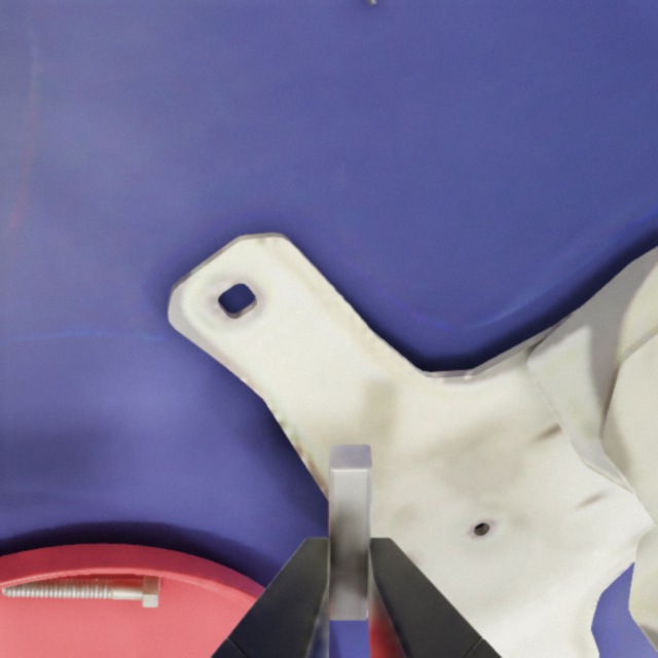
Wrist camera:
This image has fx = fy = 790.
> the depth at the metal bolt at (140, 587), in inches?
Approximately 7.1 in.
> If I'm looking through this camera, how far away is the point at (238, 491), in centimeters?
Looks like 18.4 cm.
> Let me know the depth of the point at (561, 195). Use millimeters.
About 170 mm from the camera.
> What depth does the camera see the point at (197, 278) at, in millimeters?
Somewhere near 155 mm.
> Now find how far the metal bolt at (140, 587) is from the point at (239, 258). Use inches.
About 3.2 in, straight-line.
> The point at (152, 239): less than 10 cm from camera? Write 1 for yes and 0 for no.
0
